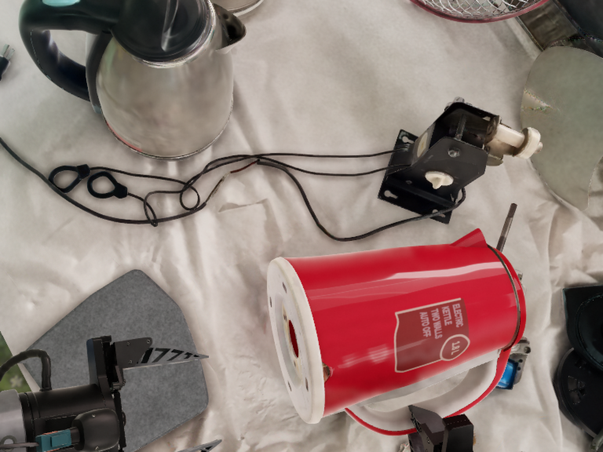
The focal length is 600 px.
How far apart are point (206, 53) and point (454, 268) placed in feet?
1.09

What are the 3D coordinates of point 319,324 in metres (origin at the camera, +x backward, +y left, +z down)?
(-0.541, -0.017, 0.089)

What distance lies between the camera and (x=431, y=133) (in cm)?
74.3

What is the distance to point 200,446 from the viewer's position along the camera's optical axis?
53.2cm

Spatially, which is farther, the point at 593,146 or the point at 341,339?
the point at 593,146

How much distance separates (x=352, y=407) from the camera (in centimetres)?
62.3

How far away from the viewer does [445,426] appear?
560 millimetres

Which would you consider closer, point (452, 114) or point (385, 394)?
point (385, 394)

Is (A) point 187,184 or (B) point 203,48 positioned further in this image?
(A) point 187,184

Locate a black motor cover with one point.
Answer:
(592, 398)

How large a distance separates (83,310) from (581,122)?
69.4cm

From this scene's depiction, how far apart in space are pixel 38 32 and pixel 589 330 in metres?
0.77

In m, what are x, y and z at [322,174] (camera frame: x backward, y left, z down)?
(-0.811, -0.028, -0.070)

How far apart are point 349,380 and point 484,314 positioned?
15.5 cm

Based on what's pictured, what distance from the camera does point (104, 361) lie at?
0.51 m

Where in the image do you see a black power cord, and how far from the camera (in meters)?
(4, 144), 0.736 meters

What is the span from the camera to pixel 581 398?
0.79m

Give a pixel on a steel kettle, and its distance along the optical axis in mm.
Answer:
(173, 99), 628 mm

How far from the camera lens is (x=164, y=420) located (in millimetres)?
691

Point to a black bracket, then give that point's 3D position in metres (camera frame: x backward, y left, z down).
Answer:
(486, 141), at (-0.674, -0.208, -0.095)

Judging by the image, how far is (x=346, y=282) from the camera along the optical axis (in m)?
0.57

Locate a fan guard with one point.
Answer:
[462,20]
